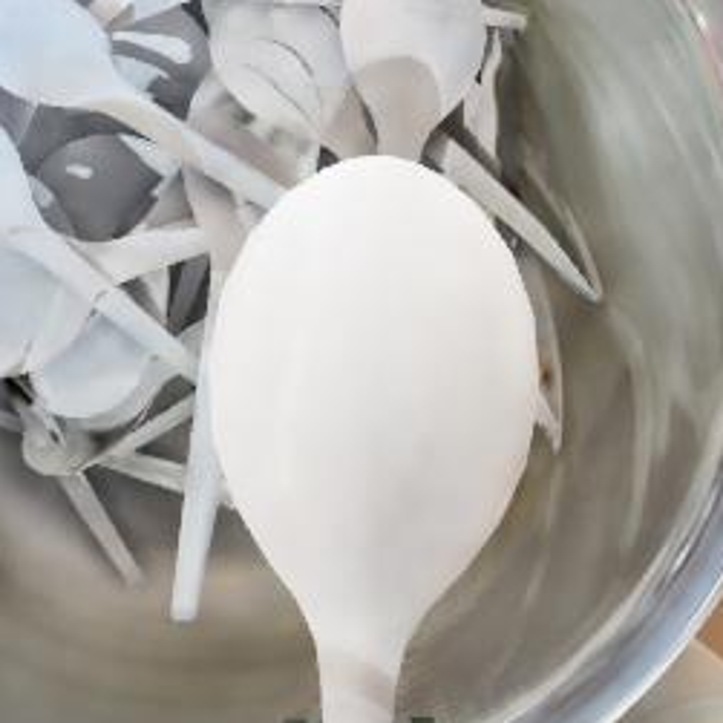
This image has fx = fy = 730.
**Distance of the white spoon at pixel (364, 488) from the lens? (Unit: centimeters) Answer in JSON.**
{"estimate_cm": 9.2}

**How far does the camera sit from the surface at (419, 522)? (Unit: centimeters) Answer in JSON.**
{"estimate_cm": 9.1}

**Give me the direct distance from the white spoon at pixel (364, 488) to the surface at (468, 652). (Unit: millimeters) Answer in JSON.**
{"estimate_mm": 105}

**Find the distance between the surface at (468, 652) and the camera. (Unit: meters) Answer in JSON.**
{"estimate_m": 0.176}

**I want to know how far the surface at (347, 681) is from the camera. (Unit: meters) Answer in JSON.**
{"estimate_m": 0.093}

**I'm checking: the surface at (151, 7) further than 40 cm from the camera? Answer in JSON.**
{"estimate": false}

